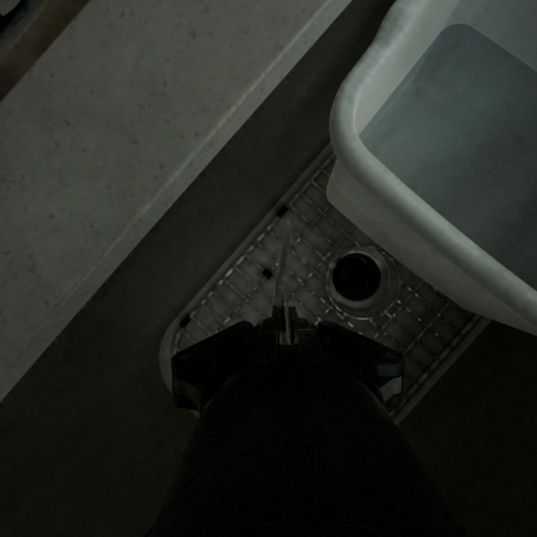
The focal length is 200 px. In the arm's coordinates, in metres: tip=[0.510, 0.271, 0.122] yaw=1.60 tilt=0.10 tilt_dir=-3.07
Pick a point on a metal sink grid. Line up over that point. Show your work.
Metal sink grid: at (269, 273)
Where the gripper would land: (282, 289)
Gap right in the picture ≈ -0.022 m
Gap up in the picture ≈ 0.031 m
Picture right, in the arm's axes = (cos(yaw), sin(yaw)) = (cos(1.60), sin(1.60)) = (-0.029, 1.000)
Picture up, in the arm's axes = (-sin(yaw), cos(yaw)) = (-1.000, -0.029)
Move = gap right * picture right + gap up * picture up = -0.022 * (-0.029, 1.000) + 0.031 * (-1.000, -0.029) = (-0.030, -0.023) m
Goal = tip + move = (0.510, 0.271) + (-0.030, -0.023) = (0.480, 0.248) m
Length of the move = sqrt((-0.030)^2 + (-0.023)^2) = 0.038 m
Lined up already (within 0.02 m)? 0.038 >= 0.02, so no
